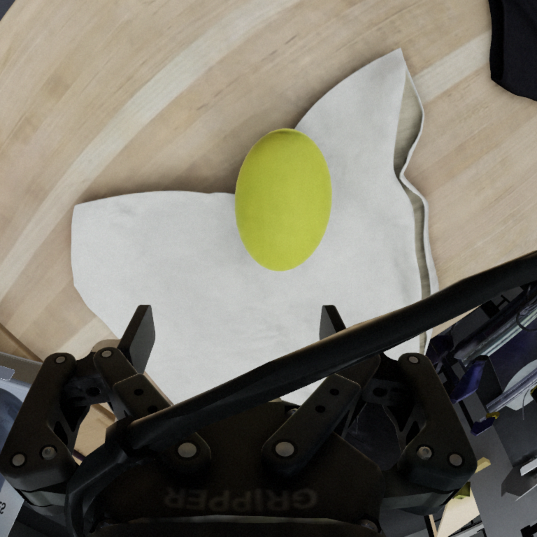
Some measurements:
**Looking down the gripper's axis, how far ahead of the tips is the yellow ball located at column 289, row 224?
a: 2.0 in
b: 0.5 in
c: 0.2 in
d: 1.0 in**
a

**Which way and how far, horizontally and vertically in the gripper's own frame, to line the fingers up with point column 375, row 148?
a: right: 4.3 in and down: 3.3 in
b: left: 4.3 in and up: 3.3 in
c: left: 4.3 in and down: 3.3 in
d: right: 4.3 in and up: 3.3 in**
d

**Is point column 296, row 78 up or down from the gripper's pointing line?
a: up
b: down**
a

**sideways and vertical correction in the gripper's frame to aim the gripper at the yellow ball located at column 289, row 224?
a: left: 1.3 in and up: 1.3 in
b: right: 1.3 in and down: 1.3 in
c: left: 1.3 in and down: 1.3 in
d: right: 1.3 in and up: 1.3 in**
d

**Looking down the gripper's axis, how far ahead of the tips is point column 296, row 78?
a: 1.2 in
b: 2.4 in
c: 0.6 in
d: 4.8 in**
d

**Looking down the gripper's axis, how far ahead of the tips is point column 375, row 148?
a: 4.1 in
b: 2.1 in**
a

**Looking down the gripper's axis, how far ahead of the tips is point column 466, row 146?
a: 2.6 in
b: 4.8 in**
b

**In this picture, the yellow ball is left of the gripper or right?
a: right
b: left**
a

